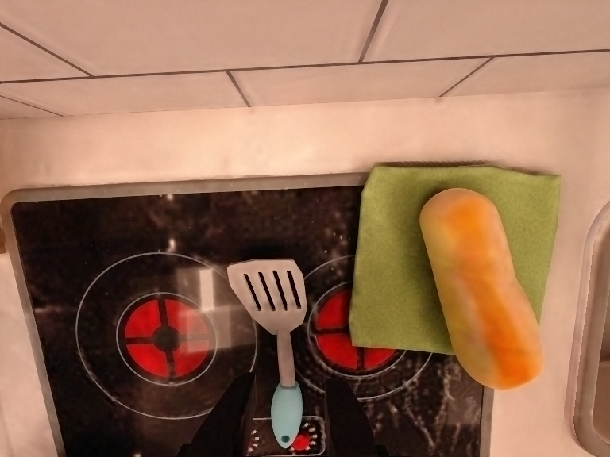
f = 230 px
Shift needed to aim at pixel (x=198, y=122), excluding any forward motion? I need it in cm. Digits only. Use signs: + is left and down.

[4.9, -14.4]

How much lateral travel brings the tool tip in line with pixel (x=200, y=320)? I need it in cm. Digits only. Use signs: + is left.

5.3

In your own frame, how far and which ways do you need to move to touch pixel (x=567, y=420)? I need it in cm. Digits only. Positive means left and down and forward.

[-17.7, 3.7, 1.3]

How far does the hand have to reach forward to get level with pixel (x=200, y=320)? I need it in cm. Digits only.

1.3

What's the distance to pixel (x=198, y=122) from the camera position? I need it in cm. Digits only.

12.2

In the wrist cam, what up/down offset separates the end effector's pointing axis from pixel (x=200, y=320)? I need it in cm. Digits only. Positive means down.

-3.2

